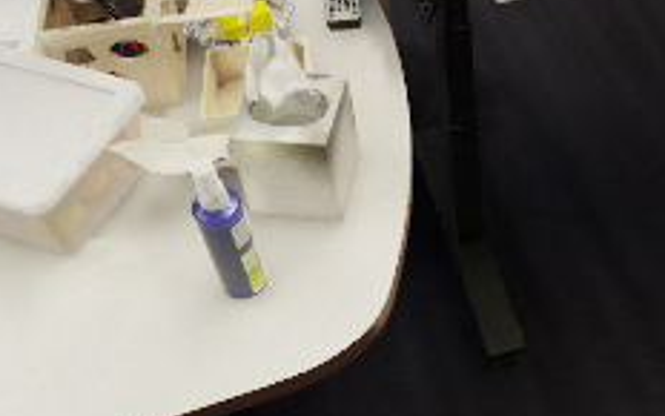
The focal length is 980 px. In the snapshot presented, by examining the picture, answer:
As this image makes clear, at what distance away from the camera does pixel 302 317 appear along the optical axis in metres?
1.076

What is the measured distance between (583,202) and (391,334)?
519mm

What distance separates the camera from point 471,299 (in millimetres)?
1853

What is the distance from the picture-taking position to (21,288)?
3.816 ft

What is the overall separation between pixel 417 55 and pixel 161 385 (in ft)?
5.157

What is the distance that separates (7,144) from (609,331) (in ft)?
3.877

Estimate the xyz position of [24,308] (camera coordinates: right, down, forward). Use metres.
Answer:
(-0.335, 0.111, 1.144)

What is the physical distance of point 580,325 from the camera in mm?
1876

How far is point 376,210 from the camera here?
1158 mm

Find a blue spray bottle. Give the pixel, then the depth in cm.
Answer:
(230, 248), 103.2 cm

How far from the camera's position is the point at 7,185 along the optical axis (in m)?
1.096

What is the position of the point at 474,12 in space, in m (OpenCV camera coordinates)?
(0.372, -0.512, 2.542)

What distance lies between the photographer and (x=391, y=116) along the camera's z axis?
1.258m

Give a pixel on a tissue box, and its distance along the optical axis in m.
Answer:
(305, 170), 1.095 m

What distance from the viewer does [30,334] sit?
1119 mm
